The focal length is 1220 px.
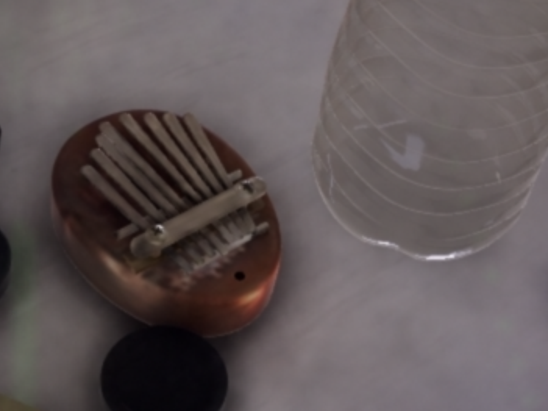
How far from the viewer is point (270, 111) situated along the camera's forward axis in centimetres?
37.4

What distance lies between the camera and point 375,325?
329 millimetres

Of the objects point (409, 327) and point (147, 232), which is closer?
point (147, 232)

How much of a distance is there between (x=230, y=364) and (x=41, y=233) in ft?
0.212

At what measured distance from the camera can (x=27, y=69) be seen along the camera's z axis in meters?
0.372

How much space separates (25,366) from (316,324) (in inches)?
3.03

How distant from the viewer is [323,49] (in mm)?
395

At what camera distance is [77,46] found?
1.250ft

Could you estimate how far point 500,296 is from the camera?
0.341 meters

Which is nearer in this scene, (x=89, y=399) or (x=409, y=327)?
(x=89, y=399)

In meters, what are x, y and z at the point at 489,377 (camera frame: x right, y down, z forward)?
(0.057, 0.046, 0.323)

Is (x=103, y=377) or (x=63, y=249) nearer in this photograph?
(x=103, y=377)

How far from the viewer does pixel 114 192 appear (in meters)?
0.315

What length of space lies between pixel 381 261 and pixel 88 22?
125mm

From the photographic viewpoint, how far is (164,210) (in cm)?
31.3

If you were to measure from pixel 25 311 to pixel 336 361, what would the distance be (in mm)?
82

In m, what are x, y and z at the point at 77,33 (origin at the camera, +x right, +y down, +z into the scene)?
(-0.062, -0.054, 0.384)
